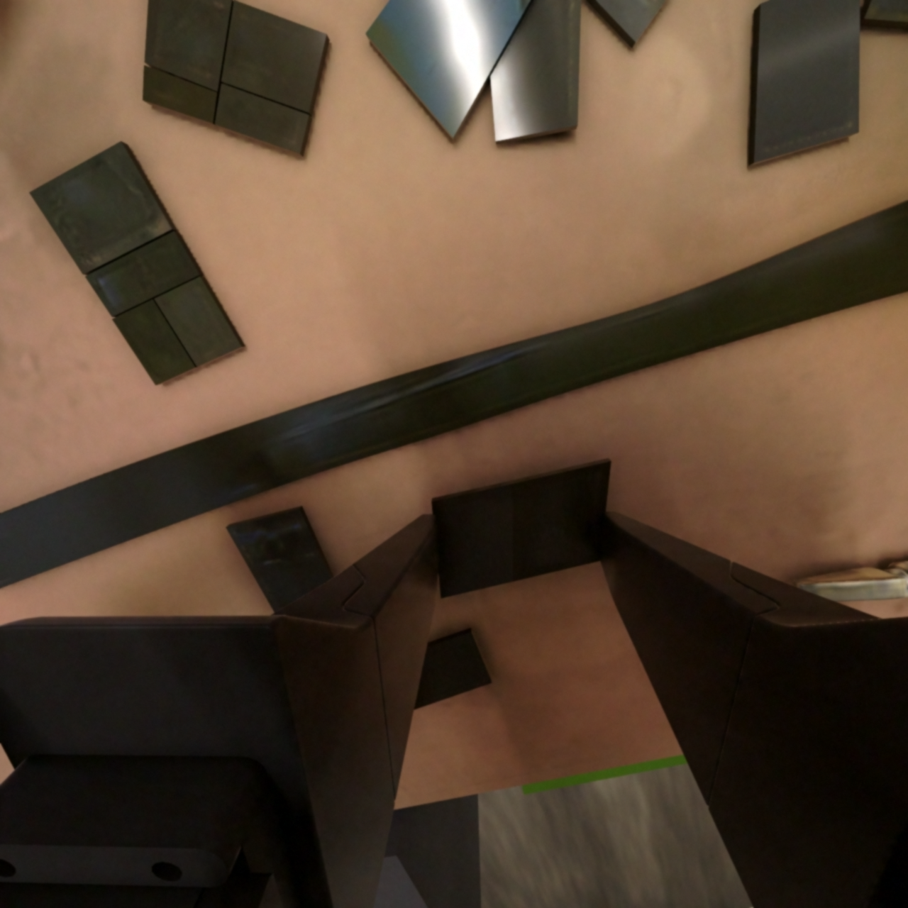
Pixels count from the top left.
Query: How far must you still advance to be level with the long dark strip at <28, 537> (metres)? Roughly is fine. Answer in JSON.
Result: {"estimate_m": 0.02}
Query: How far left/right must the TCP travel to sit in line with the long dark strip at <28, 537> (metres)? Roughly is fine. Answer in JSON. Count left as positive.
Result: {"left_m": 0.16}
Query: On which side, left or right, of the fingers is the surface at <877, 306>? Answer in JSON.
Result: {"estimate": "right"}
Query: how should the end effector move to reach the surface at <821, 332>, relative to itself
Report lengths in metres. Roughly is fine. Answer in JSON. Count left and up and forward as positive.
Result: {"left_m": -0.08, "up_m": 0.05, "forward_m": 0.02}
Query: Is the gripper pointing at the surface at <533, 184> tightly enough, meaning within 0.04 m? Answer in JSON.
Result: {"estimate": false}
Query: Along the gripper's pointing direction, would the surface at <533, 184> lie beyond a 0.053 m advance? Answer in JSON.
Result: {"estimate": false}
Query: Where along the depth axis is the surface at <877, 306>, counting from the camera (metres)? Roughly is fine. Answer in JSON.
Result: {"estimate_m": 0.11}
